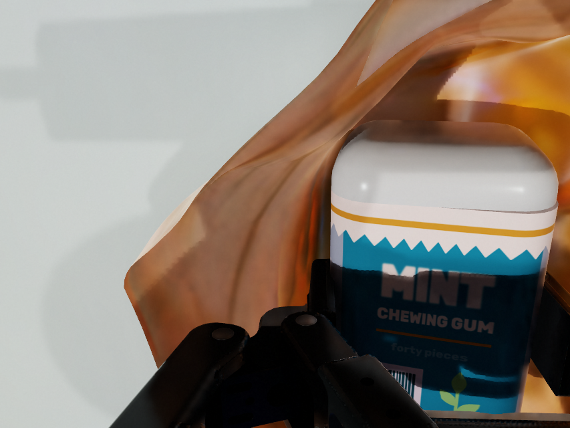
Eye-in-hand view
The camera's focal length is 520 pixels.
Operator: At what distance from the camera does point (419, 378) appear, in centimetres?
Robot: 14.1 cm
Operator: Which is further into the scene, point (460, 85) or point (180, 234)?
Robot: point (460, 85)
Operator: Looking at this photo, is point (363, 279) or point (161, 233) farther from where the picture was taken?
Robot: point (363, 279)
Operator: Give me the range from the camera to point (149, 354). (Unit: centimetres)
Robot: 26.6 cm
Operator: Estimate the distance from the camera to point (475, 182). (Unit: centimetres)
Robot: 12.0 cm
Operator: How much is the distance from point (149, 354) to point (180, 234), in centimetres?
Robot: 15.0 cm
